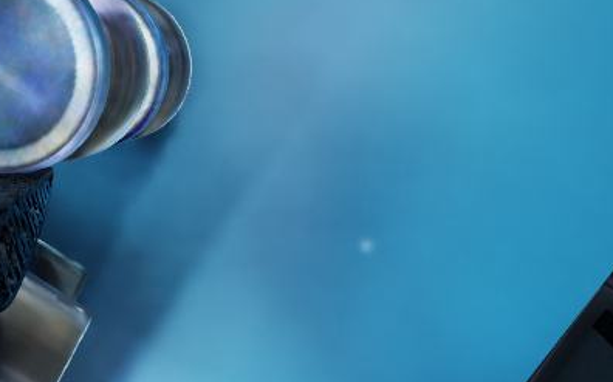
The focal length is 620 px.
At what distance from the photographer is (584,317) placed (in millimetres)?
554

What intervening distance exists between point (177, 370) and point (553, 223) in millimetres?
173

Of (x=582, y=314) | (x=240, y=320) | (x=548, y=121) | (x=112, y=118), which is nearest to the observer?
(x=112, y=118)

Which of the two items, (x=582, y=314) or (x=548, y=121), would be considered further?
(x=582, y=314)

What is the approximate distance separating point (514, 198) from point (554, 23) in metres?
0.069

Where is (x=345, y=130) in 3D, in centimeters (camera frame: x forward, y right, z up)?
(25.4, 1.6, 2.5)

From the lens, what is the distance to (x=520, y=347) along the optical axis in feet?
0.879

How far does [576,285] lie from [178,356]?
17.1cm

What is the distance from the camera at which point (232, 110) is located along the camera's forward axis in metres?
0.256

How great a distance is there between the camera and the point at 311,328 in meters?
0.273

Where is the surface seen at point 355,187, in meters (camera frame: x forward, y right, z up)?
(0.259, 0.020, 0.002)

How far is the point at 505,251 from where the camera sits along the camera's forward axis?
26.0cm

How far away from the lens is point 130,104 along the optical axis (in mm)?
191

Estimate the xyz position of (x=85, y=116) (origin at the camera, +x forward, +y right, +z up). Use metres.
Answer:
(0.163, -0.060, 0.020)

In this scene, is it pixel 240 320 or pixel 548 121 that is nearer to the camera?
pixel 548 121

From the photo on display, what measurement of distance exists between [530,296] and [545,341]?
0.066 feet

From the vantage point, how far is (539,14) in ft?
0.790

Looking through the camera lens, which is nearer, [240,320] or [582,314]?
[240,320]

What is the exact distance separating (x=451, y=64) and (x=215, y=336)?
15.3cm

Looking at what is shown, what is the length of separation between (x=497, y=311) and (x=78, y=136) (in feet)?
0.606

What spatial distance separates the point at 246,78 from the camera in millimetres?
252

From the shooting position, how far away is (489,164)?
0.831 feet

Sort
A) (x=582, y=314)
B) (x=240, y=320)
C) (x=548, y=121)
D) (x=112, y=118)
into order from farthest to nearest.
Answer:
1. (x=582, y=314)
2. (x=240, y=320)
3. (x=548, y=121)
4. (x=112, y=118)
